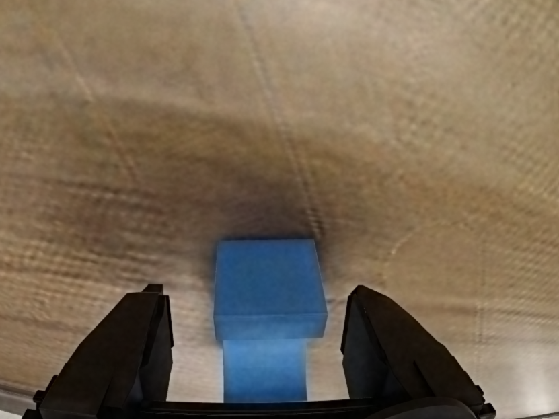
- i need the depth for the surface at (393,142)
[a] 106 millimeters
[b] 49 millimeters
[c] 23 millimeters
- a
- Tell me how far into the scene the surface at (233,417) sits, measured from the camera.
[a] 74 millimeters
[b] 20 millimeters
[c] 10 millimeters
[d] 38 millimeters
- a
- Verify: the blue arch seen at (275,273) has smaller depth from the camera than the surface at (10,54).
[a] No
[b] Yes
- a
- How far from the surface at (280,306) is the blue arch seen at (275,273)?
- 12 millimeters
